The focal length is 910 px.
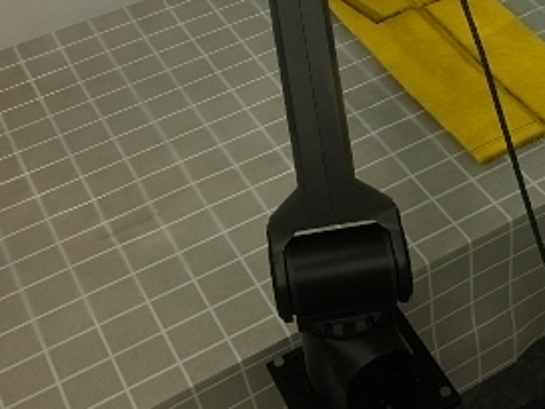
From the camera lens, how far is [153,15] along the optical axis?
46.05 inches

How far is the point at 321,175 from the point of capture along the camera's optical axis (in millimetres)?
627

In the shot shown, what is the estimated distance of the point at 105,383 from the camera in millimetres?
799

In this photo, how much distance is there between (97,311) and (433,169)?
35.3cm

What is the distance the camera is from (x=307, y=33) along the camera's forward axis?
619mm

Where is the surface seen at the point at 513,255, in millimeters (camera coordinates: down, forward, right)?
(51, 887, 242)

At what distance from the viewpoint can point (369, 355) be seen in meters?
0.644

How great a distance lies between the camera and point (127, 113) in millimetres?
1046

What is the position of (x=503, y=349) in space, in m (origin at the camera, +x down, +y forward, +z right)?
(0.158, 0.968, 0.252)

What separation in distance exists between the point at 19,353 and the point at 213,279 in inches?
7.04

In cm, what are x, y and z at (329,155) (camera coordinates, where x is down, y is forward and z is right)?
(-3.4, 62.6, 4.0)

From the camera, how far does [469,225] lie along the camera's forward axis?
85.5 centimetres

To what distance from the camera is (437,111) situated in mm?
959

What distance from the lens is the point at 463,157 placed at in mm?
919
